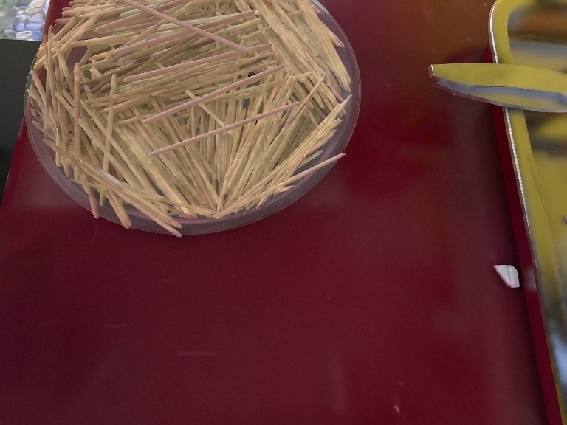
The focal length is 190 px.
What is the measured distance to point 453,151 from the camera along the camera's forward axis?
108mm

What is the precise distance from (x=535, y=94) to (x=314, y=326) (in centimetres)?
15.9

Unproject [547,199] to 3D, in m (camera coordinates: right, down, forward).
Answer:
(0.147, -0.007, 0.104)

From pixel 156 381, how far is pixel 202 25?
0.511ft

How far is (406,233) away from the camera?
0.097m

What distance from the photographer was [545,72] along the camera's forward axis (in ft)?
0.312

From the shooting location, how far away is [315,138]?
0.281ft

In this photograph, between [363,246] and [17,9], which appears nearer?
[363,246]

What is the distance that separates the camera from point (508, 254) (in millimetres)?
99

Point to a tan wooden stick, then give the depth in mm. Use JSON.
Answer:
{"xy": [281, 109], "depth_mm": 80}

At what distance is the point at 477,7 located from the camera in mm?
130

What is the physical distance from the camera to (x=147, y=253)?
86 mm

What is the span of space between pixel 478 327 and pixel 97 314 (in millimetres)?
176

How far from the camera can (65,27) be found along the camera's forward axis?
3.39 inches

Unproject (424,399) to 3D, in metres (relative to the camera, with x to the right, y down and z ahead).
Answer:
(0.063, 0.084, 0.083)

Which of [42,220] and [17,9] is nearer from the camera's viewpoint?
[42,220]

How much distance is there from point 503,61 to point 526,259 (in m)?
0.104

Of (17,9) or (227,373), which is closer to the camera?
(227,373)
